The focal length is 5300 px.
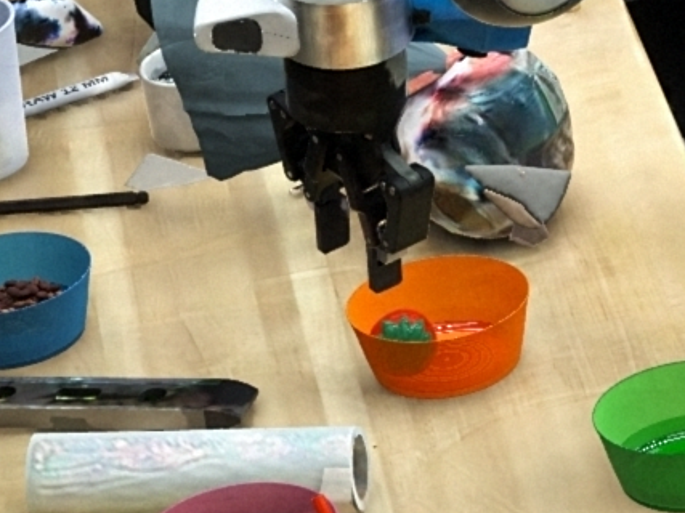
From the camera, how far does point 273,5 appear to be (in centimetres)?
315.3

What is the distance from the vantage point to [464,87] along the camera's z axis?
354.3cm

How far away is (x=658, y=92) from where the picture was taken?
3753 millimetres

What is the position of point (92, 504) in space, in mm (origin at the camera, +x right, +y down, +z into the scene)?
(-154, 153, 3280)

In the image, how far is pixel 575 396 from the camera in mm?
3364

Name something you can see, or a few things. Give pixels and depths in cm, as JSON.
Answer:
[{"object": "orange bowl", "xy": [469, 294], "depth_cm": 346.1}]

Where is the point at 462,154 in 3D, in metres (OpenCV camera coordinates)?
(0.080, -0.068, 3.532)

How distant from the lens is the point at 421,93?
3.581 m

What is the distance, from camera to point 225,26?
3165mm

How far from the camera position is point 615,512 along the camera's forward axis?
10.580 feet

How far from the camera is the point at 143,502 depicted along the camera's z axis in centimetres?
327.3
